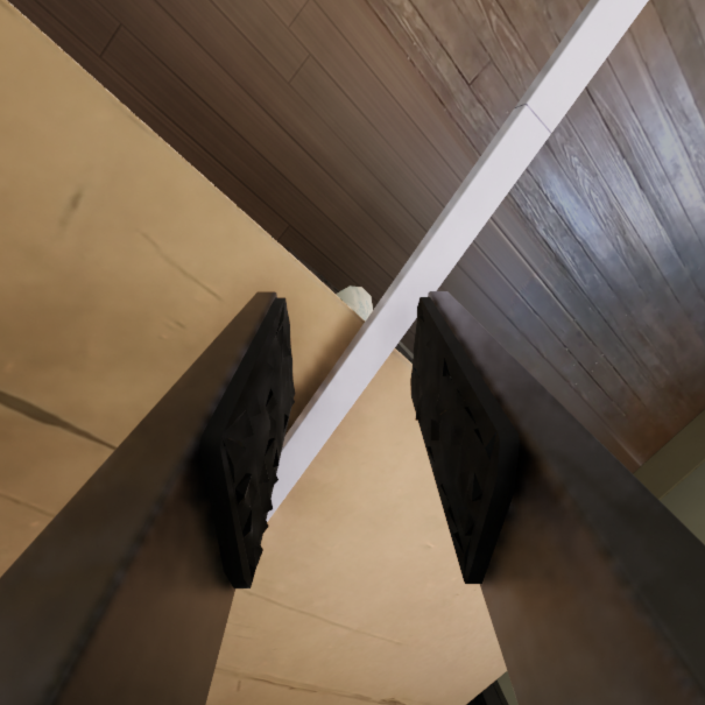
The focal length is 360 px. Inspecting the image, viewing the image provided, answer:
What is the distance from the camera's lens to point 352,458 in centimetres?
12.2

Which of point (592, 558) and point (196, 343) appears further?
point (196, 343)

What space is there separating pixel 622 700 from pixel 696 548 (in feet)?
0.035

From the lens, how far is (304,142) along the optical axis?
76.3 centimetres

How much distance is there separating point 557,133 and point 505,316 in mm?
452

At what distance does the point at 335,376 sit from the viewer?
104 mm

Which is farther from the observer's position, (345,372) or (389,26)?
(389,26)

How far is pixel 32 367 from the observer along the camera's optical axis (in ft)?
0.299

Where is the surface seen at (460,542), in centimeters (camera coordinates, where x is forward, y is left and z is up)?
(4.7, -1.4, -2.4)

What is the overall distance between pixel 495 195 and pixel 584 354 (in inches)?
48.98

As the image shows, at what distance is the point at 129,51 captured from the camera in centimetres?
65.3

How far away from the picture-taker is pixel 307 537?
131mm

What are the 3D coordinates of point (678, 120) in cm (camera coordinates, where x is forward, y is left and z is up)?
(91.4, -82.2, 58.4)

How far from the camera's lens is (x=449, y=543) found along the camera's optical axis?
15.0 centimetres

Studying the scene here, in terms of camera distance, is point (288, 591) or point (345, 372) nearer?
point (345, 372)

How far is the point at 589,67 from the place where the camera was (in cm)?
8.7

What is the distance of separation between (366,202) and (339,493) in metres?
0.808
